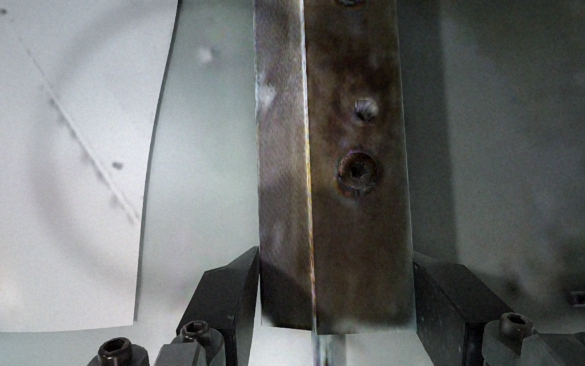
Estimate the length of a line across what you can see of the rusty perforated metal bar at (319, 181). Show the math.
Real span ≈ 4.6 cm
Edge pixels: (257, 183), (408, 180)
Apparent span = √((408 − 257)² + (183 − 180)²) = 151 px
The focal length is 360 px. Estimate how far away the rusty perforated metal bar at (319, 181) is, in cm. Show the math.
Distance = focal length × real span ÷ apparent span = 360 × 4.6 ÷ 151 = 11.0 cm
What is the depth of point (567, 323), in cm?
13.5
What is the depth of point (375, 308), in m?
0.10
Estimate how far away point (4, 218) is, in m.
0.17
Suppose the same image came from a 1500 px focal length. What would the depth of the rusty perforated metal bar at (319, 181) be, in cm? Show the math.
Distance = focal length × real span ÷ apparent span = 1500 × 4.6 ÷ 151 = 45.7 cm
